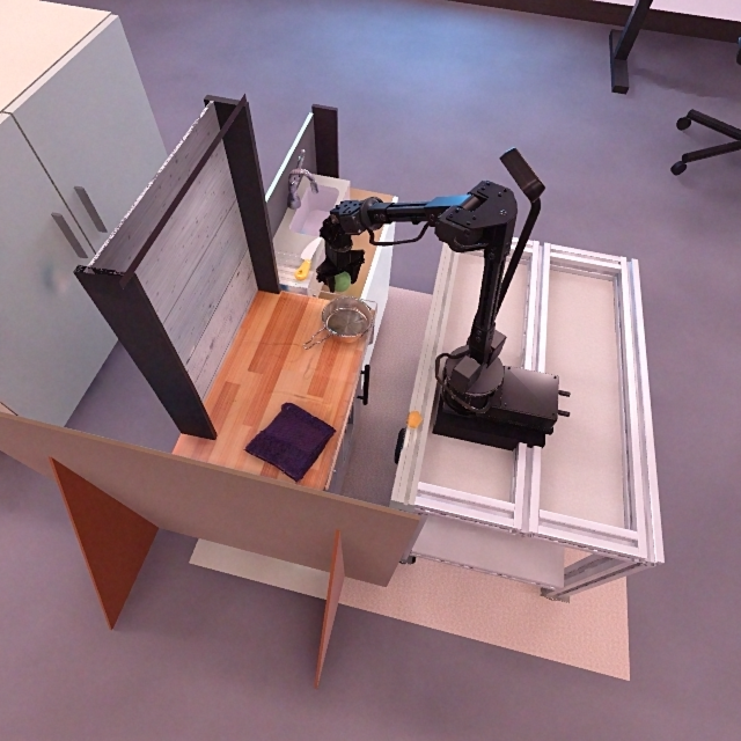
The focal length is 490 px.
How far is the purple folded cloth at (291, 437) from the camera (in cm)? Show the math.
Physical span ≈ 10.7 cm
Endpoints: (272, 465), (309, 413)
Span in pixels = √((309 - 272)² + (465 - 413)²) = 64 px
Depth = focal length × physical span / span in pixels = 490 × 10.7 / 64 = 81.9 cm
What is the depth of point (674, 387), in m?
1.526
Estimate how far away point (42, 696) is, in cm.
105.6
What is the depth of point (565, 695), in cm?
109.2
